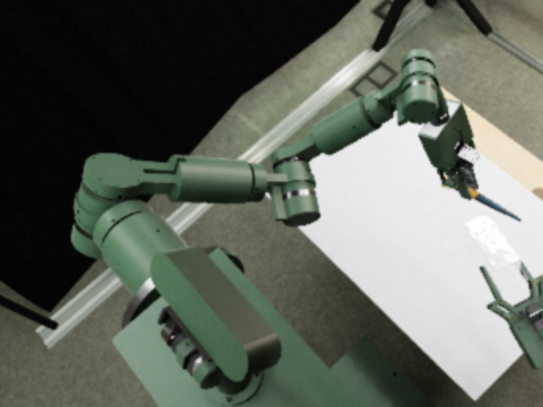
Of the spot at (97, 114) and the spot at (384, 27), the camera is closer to the spot at (97, 114).
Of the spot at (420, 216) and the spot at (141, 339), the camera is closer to the spot at (141, 339).
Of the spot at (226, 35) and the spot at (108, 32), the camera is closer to the spot at (108, 32).
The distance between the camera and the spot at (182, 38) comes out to 7.8 feet.
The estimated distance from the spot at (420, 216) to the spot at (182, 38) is 3.9 feet.
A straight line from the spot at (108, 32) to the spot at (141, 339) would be 5.1 feet long.
